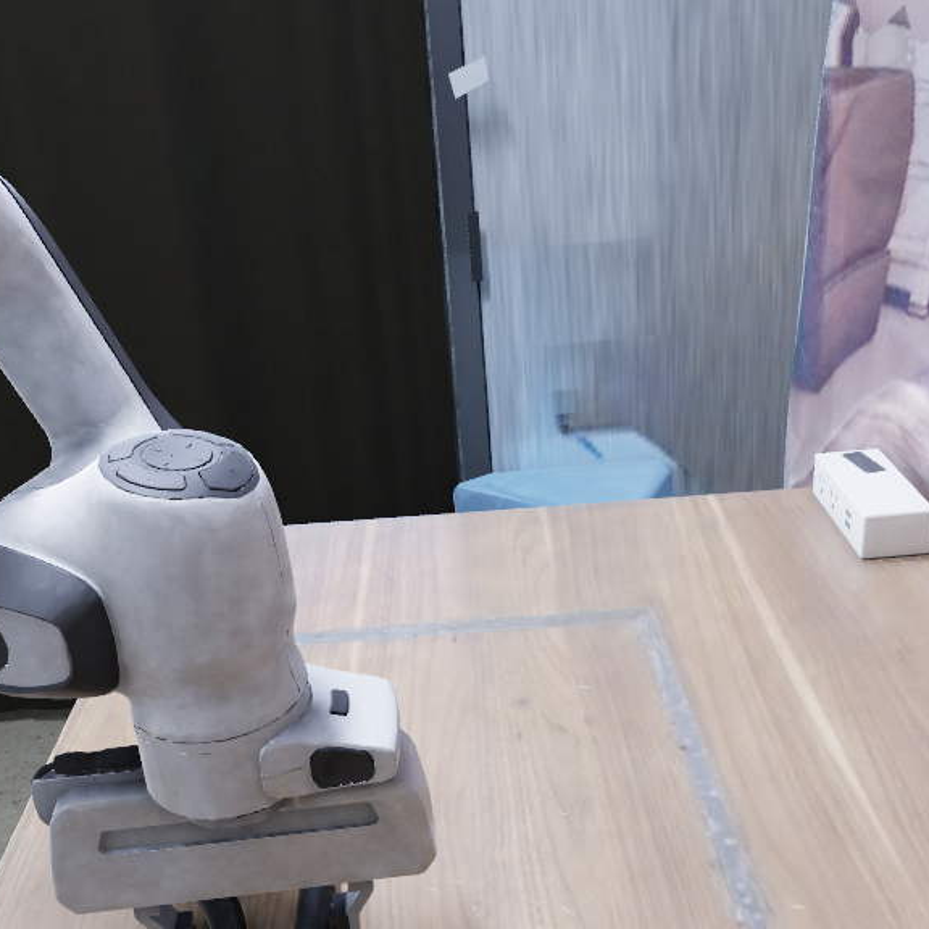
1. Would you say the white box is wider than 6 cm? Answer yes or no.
yes
